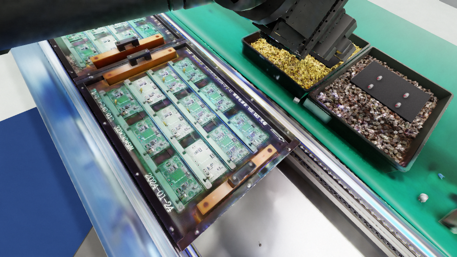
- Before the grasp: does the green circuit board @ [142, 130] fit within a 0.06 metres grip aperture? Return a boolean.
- true
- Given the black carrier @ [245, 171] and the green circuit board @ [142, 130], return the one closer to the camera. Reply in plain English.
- The black carrier is the nearer one.
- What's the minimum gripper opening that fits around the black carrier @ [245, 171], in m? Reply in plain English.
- 0.228 metres, roughly.
